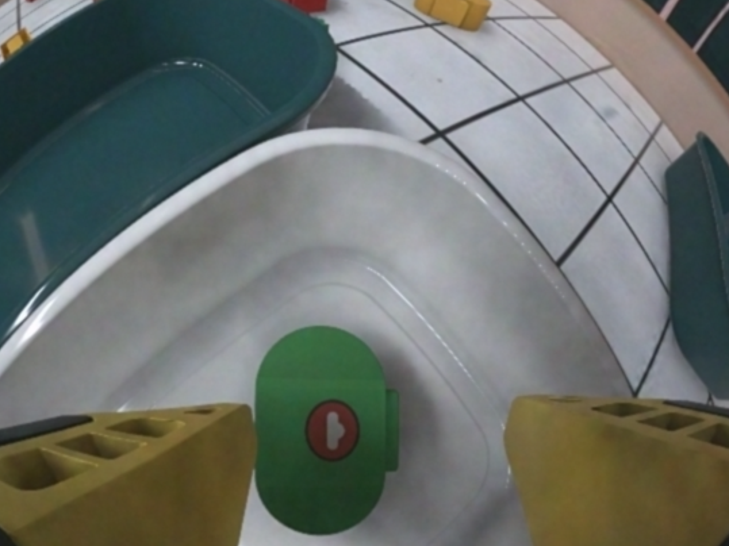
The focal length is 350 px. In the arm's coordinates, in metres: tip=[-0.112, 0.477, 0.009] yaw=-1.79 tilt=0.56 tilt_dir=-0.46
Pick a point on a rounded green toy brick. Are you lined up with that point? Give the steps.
Rounded green toy brick: pixel (317, 453)
Spot straight below the gripper: (362, 419)
Gap right in the picture ~ -0.013 m
Gap up in the picture ~ -0.009 m
Picture right, in the arm's axes = (cos(yaw), sin(yaw)) = (cos(-1.79), sin(-1.79)) = (-0.217, -0.976)
Picture up, in the arm's axes = (-sin(yaw), cos(yaw)) = (0.976, -0.217)
Move = gap right * picture right + gap up * picture up = -0.013 * (-0.217, -0.976) + (-0.009) * (0.976, -0.217) = (-0.006, 0.015) m
Goal = tip + move = (-0.112, 0.477) + (-0.006, 0.015) = (-0.118, 0.492) m
Length of the move = sqrt((-0.006)**2 + 0.015**2) = 0.016 m
Lined up (within 0.02 m)? 0.016 < 0.02, so yes
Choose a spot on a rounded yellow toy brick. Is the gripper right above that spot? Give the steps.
Rounded yellow toy brick: pixel (471, 8)
Spot straight below the gripper: (362, 419)
Gap right in the picture ~ 0.102 m
Gap up in the picture ~ 0.301 m
Picture right, in the arm's axes = (cos(yaw), sin(yaw)) = (cos(-1.79), sin(-1.79)) = (-0.217, -0.976)
Picture up, in the arm's axes = (-sin(yaw), cos(yaw)) = (0.976, -0.217)
Move = gap right * picture right + gap up * picture up = 0.102 * (-0.217, -0.976) + 0.301 * (0.976, -0.217) = (0.272, -0.165) m
Goal = tip + move = (-0.112, 0.477) + (0.272, -0.165) = (0.160, 0.312) m
Length of the move = sqrt(0.272**2 + (-0.165)**2) = 0.318 m
Lined up (within 0.02 m)? 0.318 >= 0.02, so no
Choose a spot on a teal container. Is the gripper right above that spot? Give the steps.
Teal container: pixel (722, 242)
Spot straight below the gripper: (362, 419)
Gap right in the picture ~ 0.240 m
Gap up in the picture ~ 0.084 m
Picture right, in the arm's axes = (cos(yaw), sin(yaw)) = (cos(-1.79), sin(-1.79)) = (-0.217, -0.976)
Picture up, in the arm's axes = (-sin(yaw), cos(yaw)) = (0.976, -0.217)
Move = gap right * picture right + gap up * picture up = 0.240 * (-0.217, -0.976) + 0.084 * (0.976, -0.217) = (0.030, -0.252) m
Goal = tip + move = (-0.112, 0.477) + (0.030, -0.252) = (-0.082, 0.225) m
Length of the move = sqrt(0.030**2 + (-0.252)**2) = 0.254 m
Lined up (within 0.02 m)? 0.254 >= 0.02, so no
